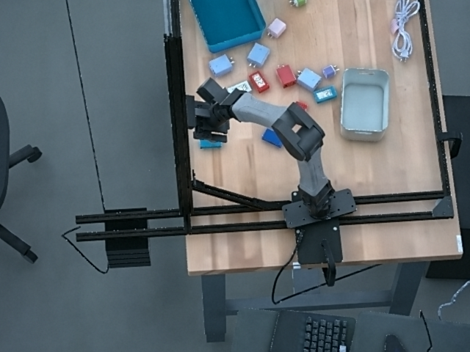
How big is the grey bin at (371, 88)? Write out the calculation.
Real span ≈ 20.4 cm
Opposite edges: (363, 140), (366, 68)
Apparent span = √((366 − 363)² + (140 − 68)²) = 72 px
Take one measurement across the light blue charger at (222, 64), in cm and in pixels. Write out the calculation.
Real span ≈ 5.9 cm
Opposite edges: (211, 70), (229, 61)
Apparent span = √((229 − 211)² + (70 − 61)²) = 20 px
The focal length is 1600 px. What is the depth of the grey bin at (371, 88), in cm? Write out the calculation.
Depth = focal length × real span ÷ apparent span = 1600 × 20.4 ÷ 72 = 453.3 cm
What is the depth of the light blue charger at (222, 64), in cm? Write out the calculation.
Depth = focal length × real span ÷ apparent span = 1600 × 5.9 ÷ 20 = 472.0 cm
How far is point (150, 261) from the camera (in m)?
4.54
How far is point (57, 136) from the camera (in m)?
5.48
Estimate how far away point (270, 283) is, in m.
5.28
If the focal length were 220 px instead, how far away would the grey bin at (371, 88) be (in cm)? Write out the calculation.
Depth = focal length × real span ÷ apparent span = 220 × 20.4 ÷ 72 = 62.3 cm
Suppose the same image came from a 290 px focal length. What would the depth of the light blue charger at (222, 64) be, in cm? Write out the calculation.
Depth = focal length × real span ÷ apparent span = 290 × 5.9 ÷ 20 = 85.5 cm
